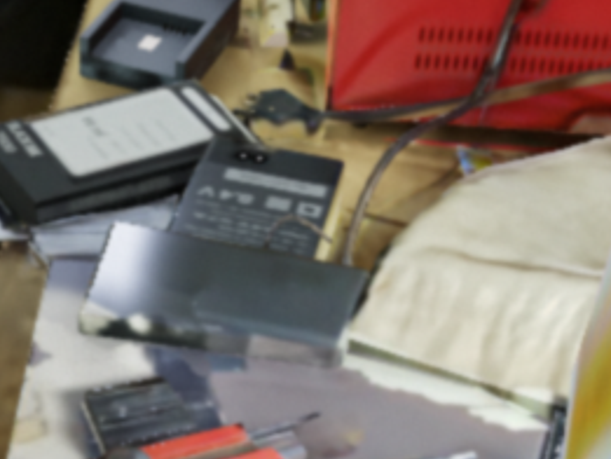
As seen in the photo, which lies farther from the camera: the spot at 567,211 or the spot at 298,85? spot at 298,85
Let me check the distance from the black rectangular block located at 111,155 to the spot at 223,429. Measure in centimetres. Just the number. 24.6
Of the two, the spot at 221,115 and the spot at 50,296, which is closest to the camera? spot at 50,296
